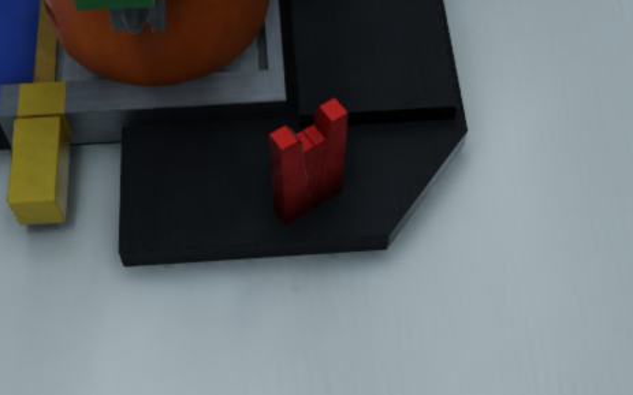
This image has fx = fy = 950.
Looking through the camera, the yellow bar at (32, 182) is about 31.4 cm away.
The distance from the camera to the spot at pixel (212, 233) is 31.7 cm.
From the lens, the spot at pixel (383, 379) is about 30.6 cm away.
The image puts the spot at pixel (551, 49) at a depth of 37.3 cm.
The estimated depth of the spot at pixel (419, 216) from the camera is 33.5 cm.
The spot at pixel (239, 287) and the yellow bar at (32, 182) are 7.7 cm apart.
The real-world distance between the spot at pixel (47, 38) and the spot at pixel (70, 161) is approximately 4.7 cm.
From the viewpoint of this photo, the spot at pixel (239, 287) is 32.1 cm away.
